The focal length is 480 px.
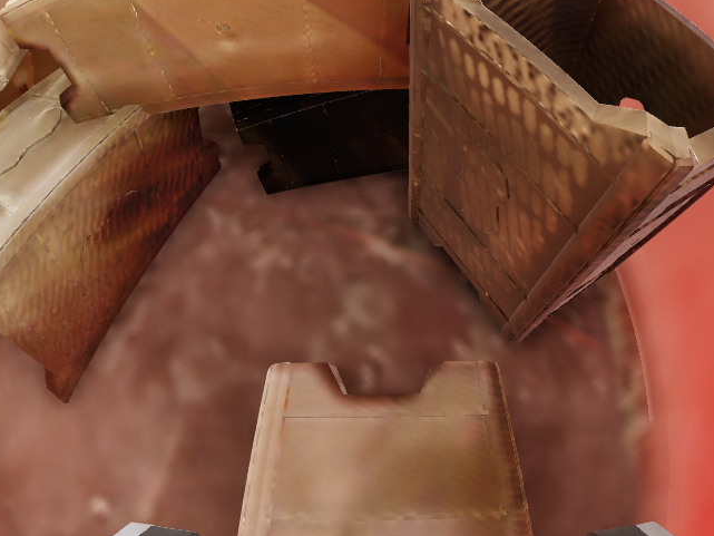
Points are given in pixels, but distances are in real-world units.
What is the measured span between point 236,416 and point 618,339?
159 mm

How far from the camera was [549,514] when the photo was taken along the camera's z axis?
0.501 feet

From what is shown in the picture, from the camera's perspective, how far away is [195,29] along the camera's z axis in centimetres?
13.0

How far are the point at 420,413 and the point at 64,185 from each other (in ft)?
0.422

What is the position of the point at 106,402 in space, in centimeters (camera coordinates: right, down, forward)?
(-10.4, 5.2, 17.5)

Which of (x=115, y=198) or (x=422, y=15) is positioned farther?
(x=115, y=198)

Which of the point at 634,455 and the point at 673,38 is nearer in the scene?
the point at 673,38

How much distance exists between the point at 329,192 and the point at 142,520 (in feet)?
0.521

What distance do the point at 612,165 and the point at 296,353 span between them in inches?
5.26

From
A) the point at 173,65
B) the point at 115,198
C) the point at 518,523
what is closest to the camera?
the point at 518,523

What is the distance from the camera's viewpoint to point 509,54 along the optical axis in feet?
0.315

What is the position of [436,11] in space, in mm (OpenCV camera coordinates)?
(19, -66, 111)

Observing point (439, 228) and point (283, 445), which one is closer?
point (283, 445)

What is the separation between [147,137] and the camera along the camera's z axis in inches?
6.51

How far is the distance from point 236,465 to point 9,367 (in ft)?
0.402

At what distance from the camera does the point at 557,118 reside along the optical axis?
9.4 centimetres

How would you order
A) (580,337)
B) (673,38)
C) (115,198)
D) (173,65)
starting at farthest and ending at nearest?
(580,337), (115,198), (173,65), (673,38)

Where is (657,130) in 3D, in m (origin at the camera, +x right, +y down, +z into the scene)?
(0.053, -0.027, 0.074)

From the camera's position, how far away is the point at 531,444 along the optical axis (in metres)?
0.165

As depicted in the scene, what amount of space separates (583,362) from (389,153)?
0.400 feet

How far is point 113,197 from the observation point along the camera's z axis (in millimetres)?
162

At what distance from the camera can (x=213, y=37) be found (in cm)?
13.4

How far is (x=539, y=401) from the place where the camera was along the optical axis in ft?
0.566
